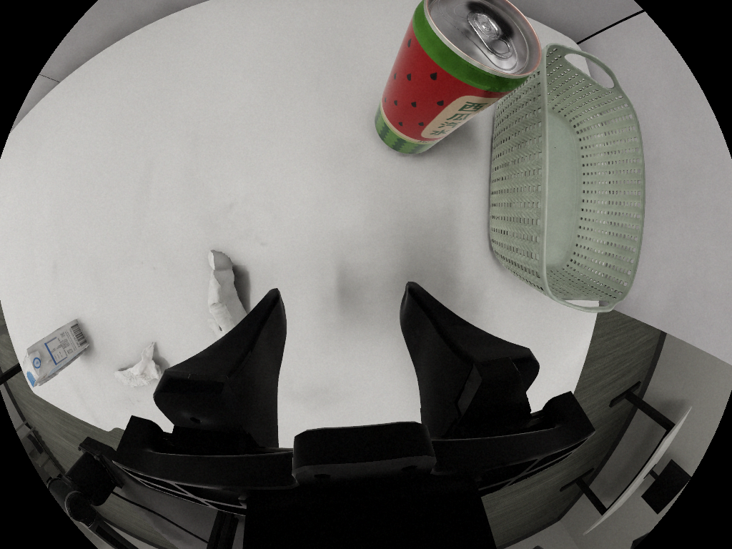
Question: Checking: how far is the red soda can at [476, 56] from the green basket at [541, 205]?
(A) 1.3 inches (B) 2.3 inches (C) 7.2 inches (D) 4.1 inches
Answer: D

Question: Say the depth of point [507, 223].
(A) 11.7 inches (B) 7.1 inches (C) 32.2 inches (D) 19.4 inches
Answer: B

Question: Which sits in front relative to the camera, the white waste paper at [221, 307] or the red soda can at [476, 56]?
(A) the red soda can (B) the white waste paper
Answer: A

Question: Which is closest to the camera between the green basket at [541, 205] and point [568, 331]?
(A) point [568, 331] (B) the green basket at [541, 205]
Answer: B

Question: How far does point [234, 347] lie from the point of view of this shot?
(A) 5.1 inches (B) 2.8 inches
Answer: B

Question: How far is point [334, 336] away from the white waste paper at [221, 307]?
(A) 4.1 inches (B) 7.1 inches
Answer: A

